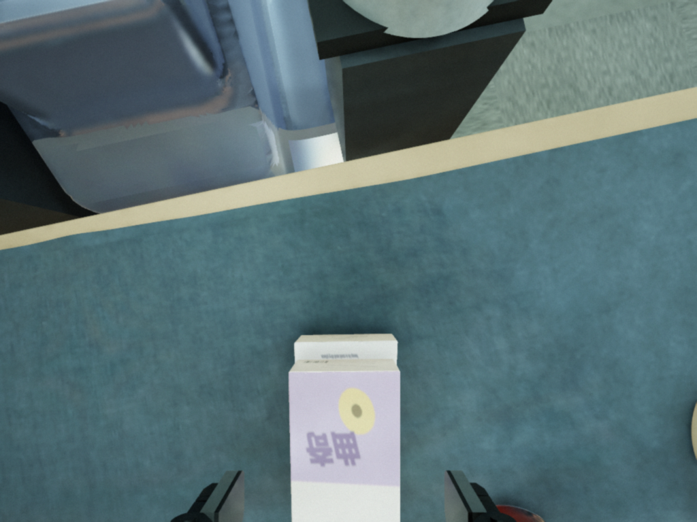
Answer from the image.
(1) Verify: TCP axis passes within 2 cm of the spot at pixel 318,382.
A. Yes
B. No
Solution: B
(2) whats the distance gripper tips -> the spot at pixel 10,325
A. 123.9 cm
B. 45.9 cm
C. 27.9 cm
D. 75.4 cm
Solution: C
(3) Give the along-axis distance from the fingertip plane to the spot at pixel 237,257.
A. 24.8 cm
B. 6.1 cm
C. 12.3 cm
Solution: C
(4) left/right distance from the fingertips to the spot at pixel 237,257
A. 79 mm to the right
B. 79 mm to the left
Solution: B
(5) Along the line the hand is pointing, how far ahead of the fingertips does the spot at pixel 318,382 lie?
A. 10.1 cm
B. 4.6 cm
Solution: B
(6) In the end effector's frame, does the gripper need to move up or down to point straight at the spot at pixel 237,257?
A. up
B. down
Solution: A
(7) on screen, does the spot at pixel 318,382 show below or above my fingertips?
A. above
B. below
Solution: A
